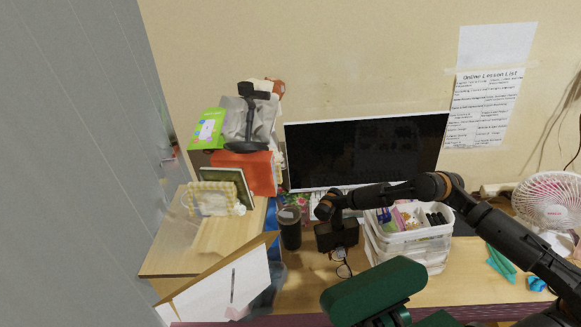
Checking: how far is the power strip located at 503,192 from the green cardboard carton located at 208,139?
about 1168 mm
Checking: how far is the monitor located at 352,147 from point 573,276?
about 688 mm
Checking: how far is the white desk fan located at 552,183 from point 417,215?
about 419 mm
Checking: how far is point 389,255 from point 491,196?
about 610 mm
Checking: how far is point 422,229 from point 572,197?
about 452 mm
